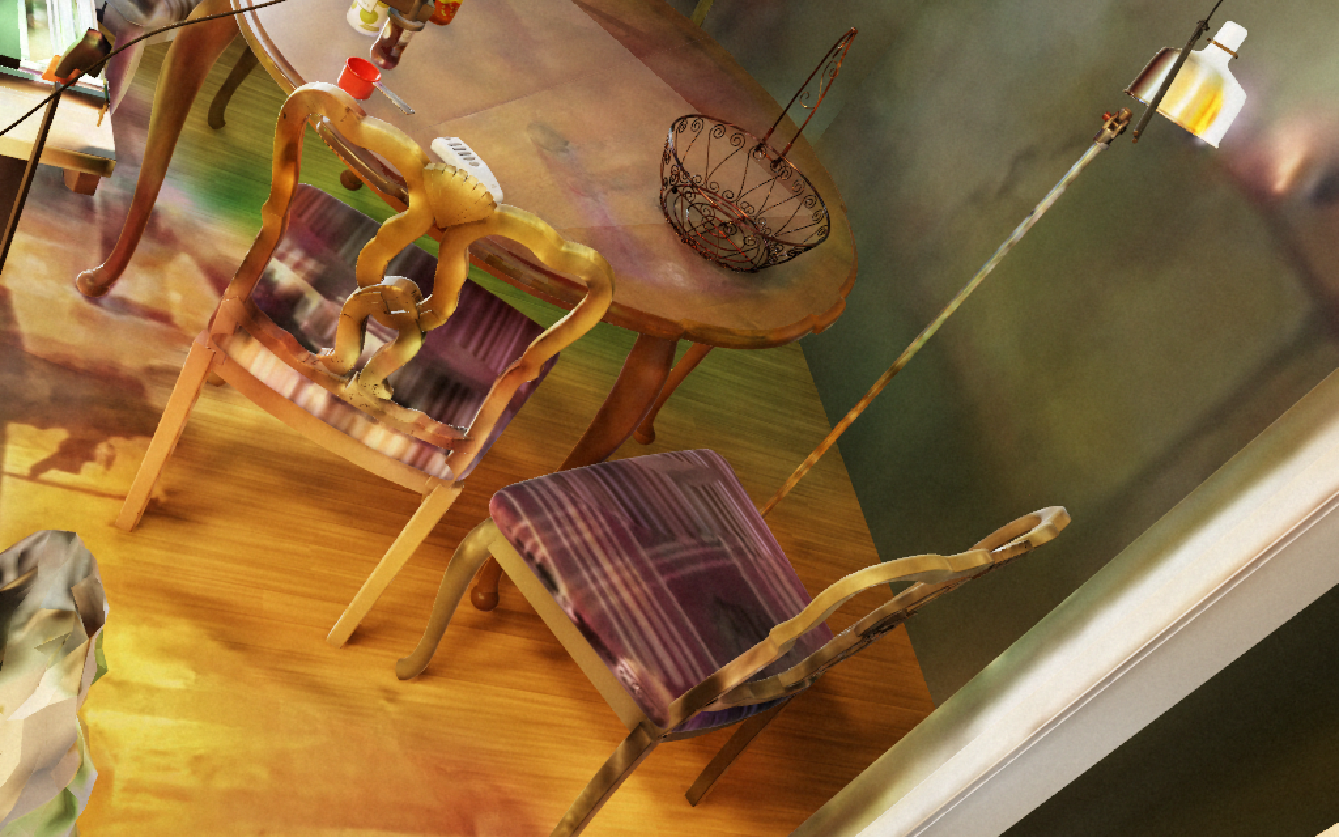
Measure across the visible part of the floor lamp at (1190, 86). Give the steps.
Real size ~ 18.9 cm
Edge pixels: (1160, 50), (1226, 129)
Size in the image = sqrt((1226 - 1160)**2 + (129 - 50)**2) = 103 px
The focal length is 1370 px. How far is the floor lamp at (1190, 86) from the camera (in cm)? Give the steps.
Distance from the camera = focal length * real size / size in the image = 1370 * 18.9 / 103 = 251.4 cm
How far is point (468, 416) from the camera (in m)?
2.043
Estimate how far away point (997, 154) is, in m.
3.226
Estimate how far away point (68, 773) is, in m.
1.272
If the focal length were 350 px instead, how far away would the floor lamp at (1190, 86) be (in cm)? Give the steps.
Distance from the camera = focal length * real size / size in the image = 350 * 18.9 / 103 = 64.2 cm
